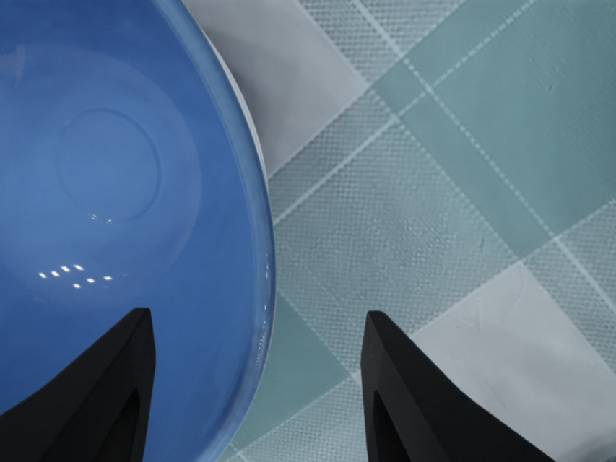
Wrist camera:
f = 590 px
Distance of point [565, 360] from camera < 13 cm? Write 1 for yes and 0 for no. 0
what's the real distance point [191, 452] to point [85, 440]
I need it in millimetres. Around 69 mm, point to point.
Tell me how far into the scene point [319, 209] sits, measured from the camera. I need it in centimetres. 20.6 cm or so.
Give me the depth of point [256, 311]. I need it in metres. 0.121 m.
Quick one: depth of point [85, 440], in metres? Depth: 0.076 m.
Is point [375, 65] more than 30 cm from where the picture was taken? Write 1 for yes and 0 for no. 0
